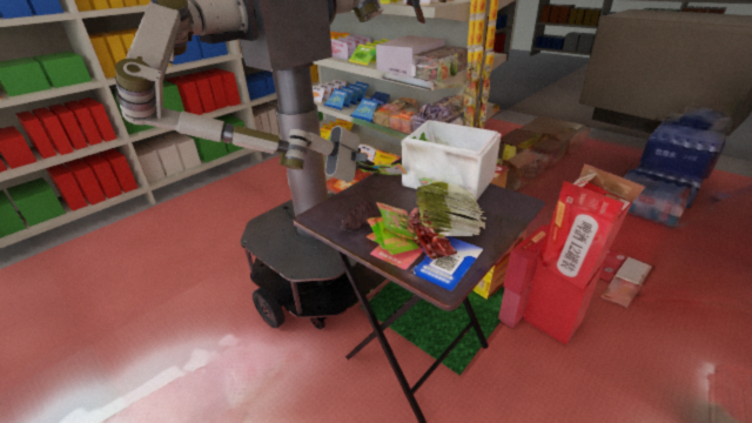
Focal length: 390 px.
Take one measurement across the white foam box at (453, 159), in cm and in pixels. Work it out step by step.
True size: about 33.8 cm
Edges: (402, 151), (495, 167)
Size in pixels = sqrt((495 - 402)^2 + (167 - 151)^2) = 94 px
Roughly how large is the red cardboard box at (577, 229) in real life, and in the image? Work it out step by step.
True size: about 43.1 cm
Edges: (554, 272), (610, 172)
Size in pixels = sqrt((610 - 554)^2 + (272 - 172)^2) = 115 px
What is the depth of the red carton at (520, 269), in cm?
167.7
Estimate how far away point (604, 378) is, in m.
1.53
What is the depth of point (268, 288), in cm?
178.7
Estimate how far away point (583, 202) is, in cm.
132.1
